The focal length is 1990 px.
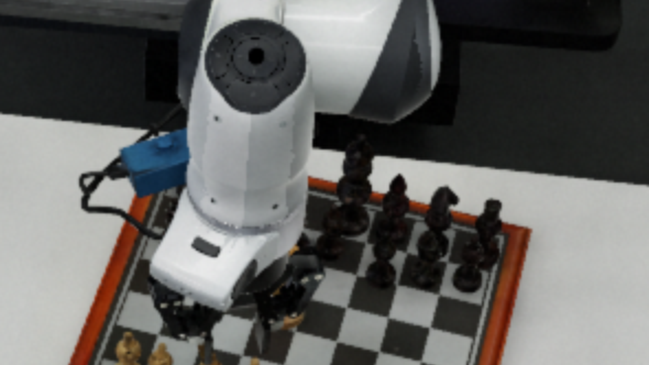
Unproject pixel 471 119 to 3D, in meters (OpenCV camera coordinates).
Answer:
(0.219, -0.093, 2.982)

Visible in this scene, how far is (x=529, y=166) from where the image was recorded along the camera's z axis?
9.622ft

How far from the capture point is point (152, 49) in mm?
2767

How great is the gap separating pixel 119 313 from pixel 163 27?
1.045 ft

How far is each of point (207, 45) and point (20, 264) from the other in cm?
56.6

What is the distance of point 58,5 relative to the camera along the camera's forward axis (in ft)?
6.41

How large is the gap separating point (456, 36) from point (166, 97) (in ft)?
2.86

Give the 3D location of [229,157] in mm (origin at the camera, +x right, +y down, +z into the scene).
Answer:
(-64, -17, 1353)

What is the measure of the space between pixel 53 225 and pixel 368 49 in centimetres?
56.8

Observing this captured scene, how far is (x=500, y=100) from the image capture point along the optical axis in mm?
3011

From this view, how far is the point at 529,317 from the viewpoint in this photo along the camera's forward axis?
6.065ft

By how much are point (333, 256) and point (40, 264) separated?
27.2cm

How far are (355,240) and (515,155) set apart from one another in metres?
1.11

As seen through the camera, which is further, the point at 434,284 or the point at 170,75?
the point at 170,75

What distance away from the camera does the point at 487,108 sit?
3.00 m

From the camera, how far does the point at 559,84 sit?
9.972 feet

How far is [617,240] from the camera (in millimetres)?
1914

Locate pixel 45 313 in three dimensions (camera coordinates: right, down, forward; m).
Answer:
(-0.255, 0.120, 1.812)

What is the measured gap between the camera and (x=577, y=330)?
6.047 ft
